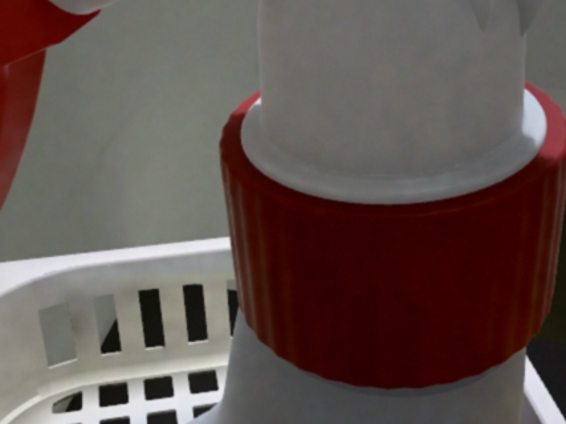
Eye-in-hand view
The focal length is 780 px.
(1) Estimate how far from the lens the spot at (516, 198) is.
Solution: The depth is 5.7 centimeters.
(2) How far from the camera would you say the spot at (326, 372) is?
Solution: Maybe 6.5 centimeters.
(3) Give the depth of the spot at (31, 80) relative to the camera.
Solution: 7.8 centimeters or so.
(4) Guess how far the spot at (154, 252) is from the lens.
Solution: 24.3 centimeters or so.
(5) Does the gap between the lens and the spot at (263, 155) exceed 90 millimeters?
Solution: No
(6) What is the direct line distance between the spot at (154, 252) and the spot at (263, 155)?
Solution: Around 18.5 centimeters, point to point.
